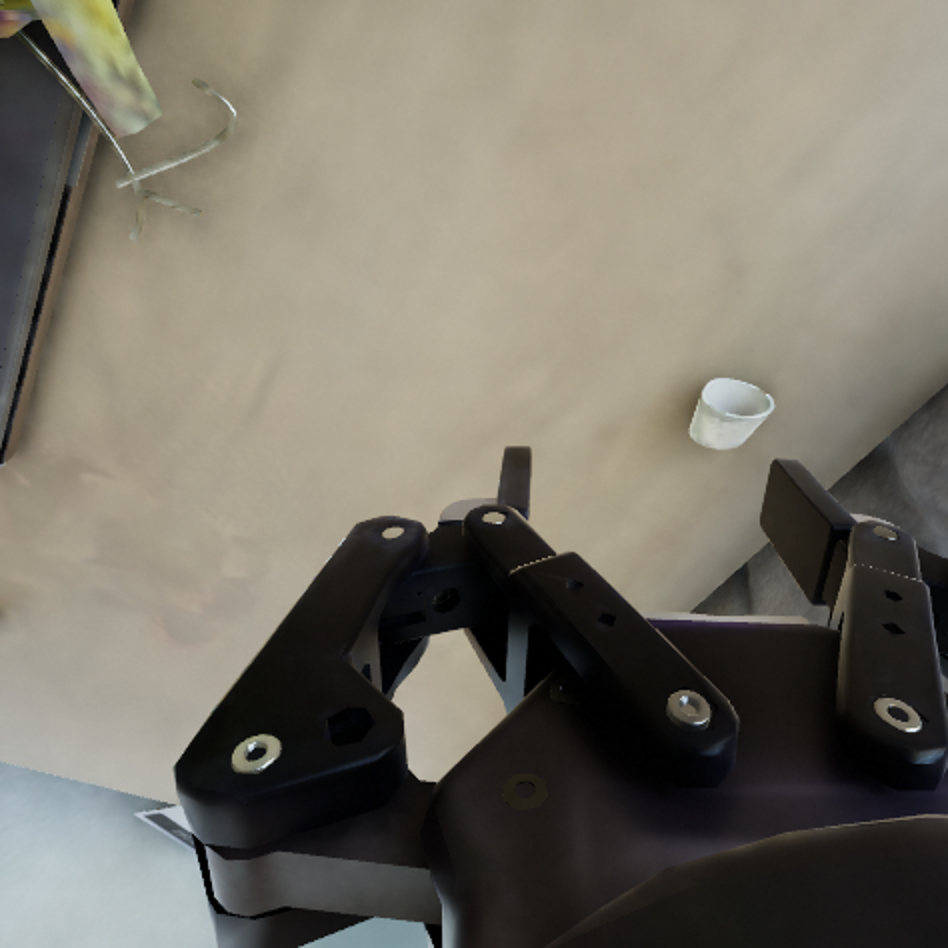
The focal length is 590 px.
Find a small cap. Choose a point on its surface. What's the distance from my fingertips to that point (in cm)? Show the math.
Where the fingertips would meet: pixel (644, 475), depth ≈ 17.2 cm
Small cap: pixel (715, 417), depth ≈ 21.2 cm
Ahead = object depth - fingertip depth = 21.2 - 17.2 = 4.0 cm
Right of the fingertips ≈ 3.1 cm
Down from the fingertips ≈ -1.6 cm
Distance = sqrt(ahead^2 + right^2 + down^2) = sqrt(4.0^2 + 3.1^2 + (-1.6)^2) = 5.3 cm
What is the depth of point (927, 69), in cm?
17.3
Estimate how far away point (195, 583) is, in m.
0.304
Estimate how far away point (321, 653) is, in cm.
8.1
